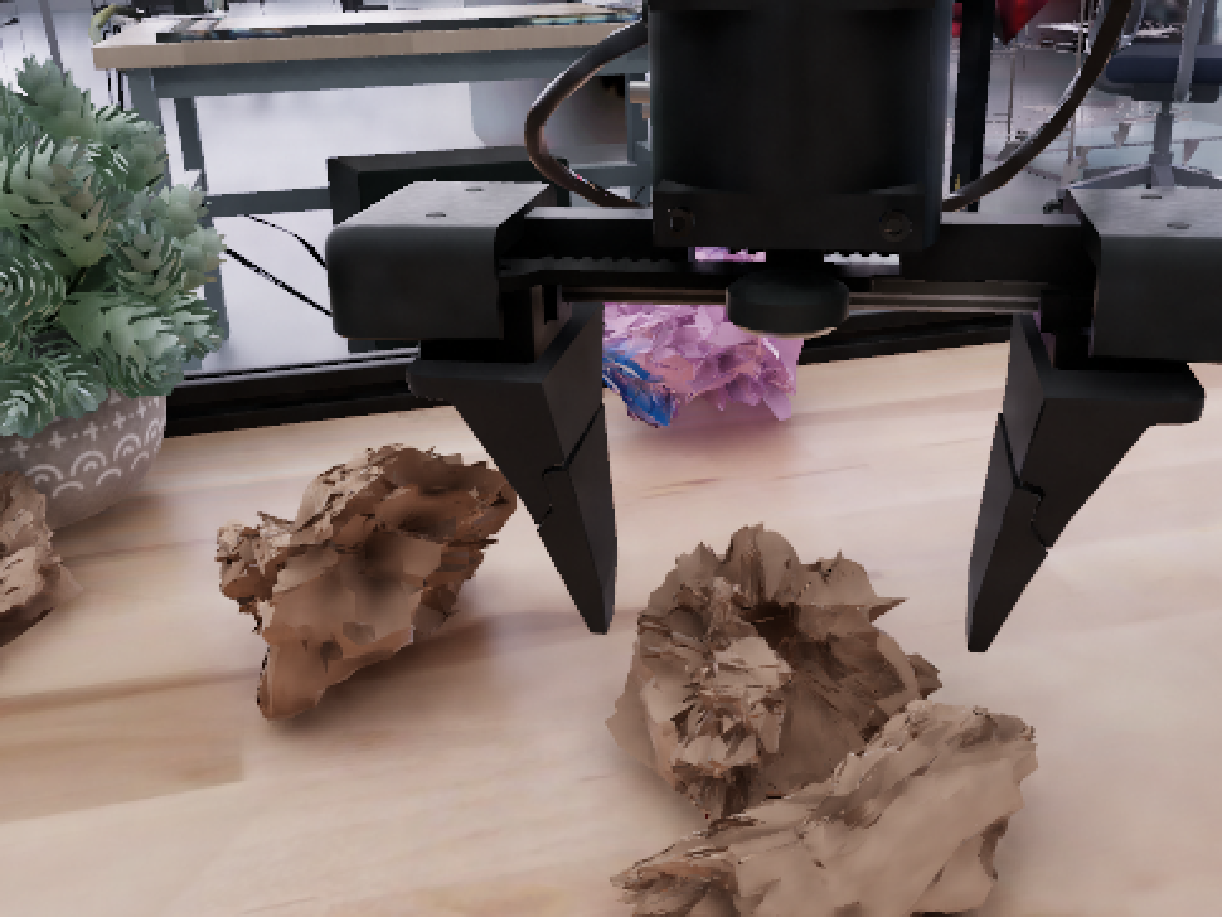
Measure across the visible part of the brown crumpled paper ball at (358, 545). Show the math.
Real span ≈ 4.6 cm
Endpoints: (320, 474), (410, 644)
Span in the image = √((410 − 320)² + (644 − 474)²) = 192 px
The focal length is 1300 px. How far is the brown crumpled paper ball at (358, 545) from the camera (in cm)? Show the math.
Depth = focal length × real span / span in the image = 1300 × 4.6 / 192 = 31.1 cm
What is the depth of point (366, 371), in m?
0.497
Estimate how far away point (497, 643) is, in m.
0.340
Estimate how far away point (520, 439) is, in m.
0.257
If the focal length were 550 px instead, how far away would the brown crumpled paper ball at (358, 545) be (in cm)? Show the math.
Depth = focal length × real span / span in the image = 550 × 4.6 / 192 = 13.2 cm
